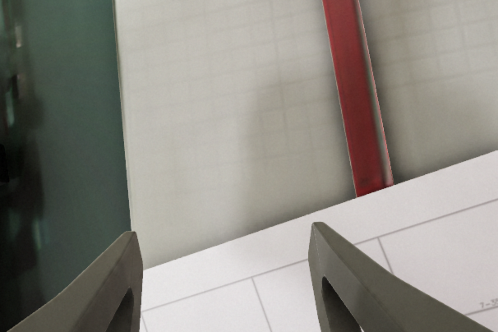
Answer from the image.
Does pixel column 167, row 21 appear on the right-hand side relative to the gripper? Yes or no? No
Is the gap between the fingertips and pixel column 398, row 179 smaller than 0.05 metres? Yes or no? No
Robot, how far forward along the gripper's pointing direction is pixel column 149, row 191 from your fingertips? 0.10 metres.
